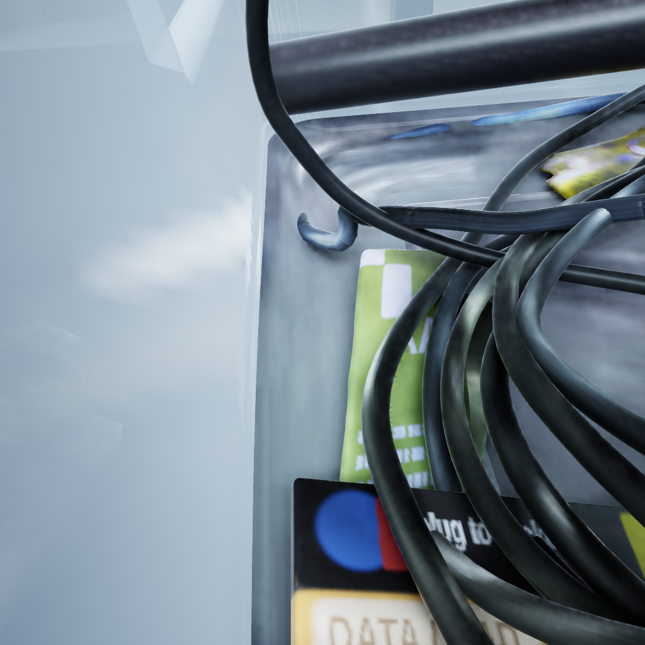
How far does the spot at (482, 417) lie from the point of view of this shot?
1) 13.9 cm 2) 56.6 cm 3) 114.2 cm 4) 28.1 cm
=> 1
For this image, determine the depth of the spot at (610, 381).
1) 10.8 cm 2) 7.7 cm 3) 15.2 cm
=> 3
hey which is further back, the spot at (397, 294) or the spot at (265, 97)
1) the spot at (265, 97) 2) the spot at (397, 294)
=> 2
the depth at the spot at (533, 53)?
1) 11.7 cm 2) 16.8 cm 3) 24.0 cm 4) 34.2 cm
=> 2
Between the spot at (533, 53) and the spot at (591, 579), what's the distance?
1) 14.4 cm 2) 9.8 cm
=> 1
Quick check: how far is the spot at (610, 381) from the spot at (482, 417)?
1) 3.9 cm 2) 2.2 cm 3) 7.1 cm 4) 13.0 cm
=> 1
